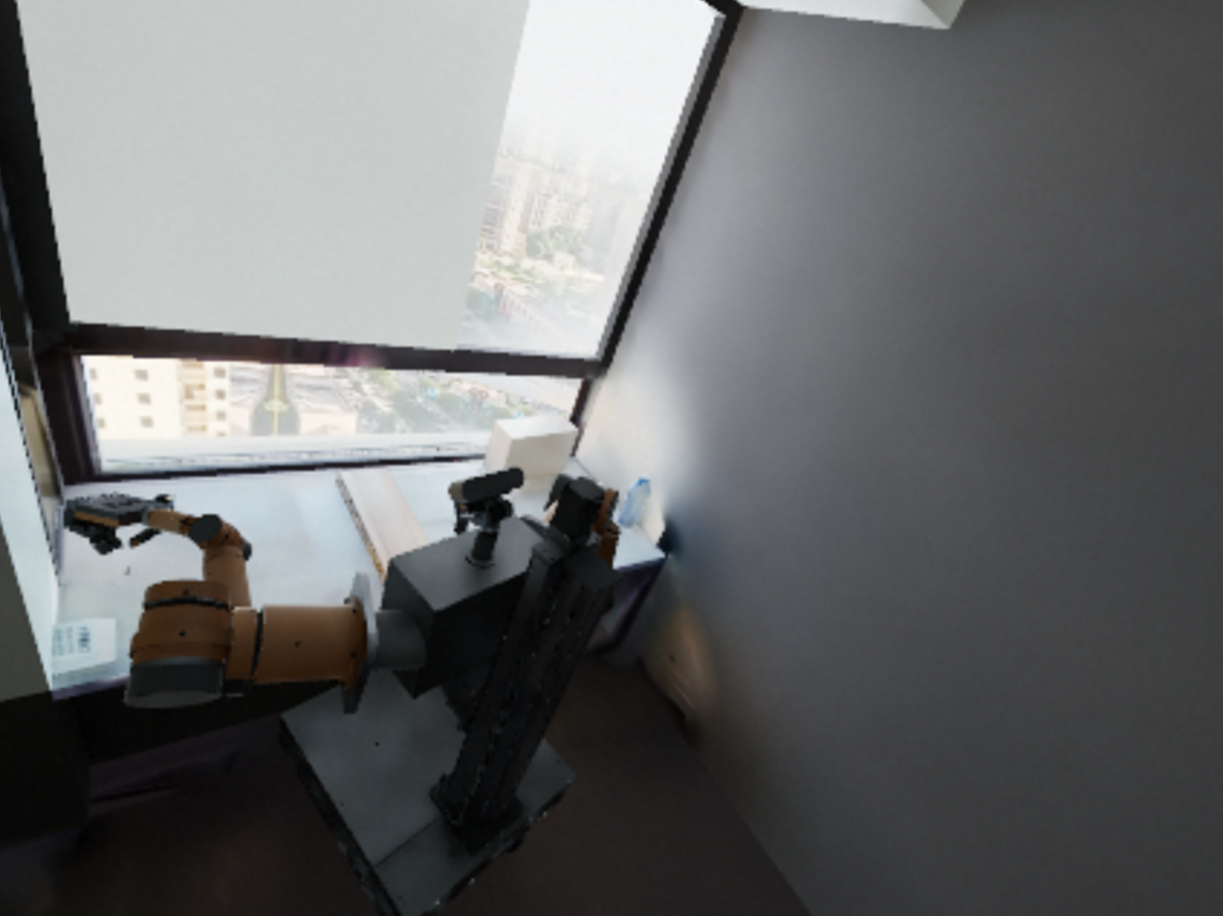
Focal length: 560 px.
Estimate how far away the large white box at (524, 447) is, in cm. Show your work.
Real size ≈ 39.2 cm
Edges: (485, 451), (575, 443)
Size in the image = √((575 - 485)² + (451 - 443)²) = 90 px
Depth = focal length × real size / size in the image = 560 × 39.2 / 90 = 243.9 cm
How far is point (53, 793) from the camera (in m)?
1.337
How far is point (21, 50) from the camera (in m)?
1.088
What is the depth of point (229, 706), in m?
1.697
